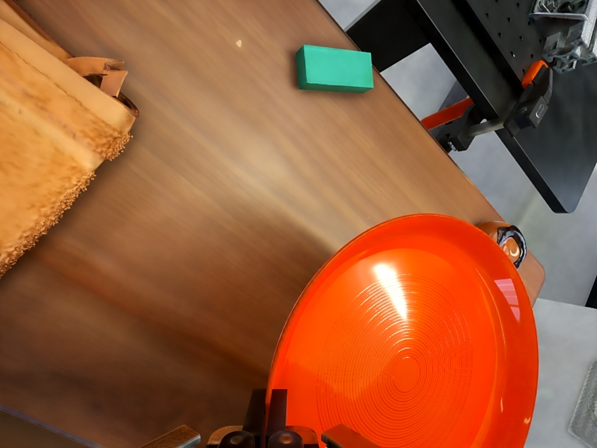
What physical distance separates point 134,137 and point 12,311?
0.395 feet

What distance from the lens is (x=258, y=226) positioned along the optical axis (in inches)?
10.14

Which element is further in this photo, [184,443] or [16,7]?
[16,7]

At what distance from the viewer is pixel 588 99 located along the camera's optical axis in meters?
0.469

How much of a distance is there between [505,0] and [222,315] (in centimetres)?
43.0

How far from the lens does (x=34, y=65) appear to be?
0.570 feet

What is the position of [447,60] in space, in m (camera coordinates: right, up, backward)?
(0.158, 0.173, -0.372)

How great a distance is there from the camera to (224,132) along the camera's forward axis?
246 mm

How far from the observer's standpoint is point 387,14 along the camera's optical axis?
45.6 centimetres

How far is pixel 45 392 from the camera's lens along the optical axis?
8.00 inches

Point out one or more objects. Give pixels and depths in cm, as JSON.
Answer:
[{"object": "green block", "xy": [314, 59], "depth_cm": 25.9}]

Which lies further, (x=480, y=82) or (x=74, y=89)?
(x=480, y=82)

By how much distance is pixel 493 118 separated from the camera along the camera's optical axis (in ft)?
1.303

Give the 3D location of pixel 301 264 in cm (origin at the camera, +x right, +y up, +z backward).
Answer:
(0.2, -3.1, -27.3)

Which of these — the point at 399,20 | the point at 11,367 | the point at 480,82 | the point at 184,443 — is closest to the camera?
the point at 184,443

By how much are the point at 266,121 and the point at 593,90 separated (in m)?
0.484

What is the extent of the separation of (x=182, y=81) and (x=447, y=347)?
241 mm

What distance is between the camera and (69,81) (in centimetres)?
17.8
